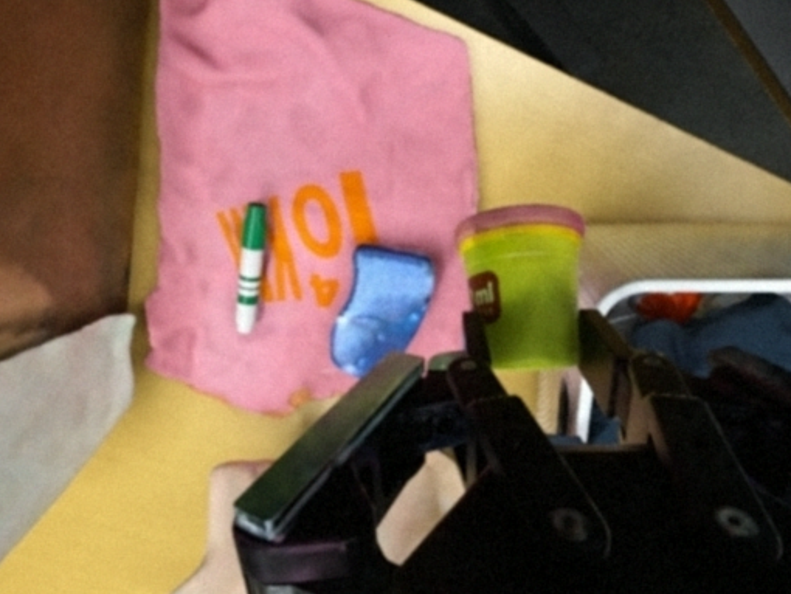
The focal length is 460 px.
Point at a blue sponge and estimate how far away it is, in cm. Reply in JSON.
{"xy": [366, 320], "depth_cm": 39.0}
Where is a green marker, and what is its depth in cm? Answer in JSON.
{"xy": [248, 267], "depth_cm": 39.1}
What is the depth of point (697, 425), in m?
0.09
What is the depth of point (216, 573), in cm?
30.8
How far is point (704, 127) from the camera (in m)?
1.07
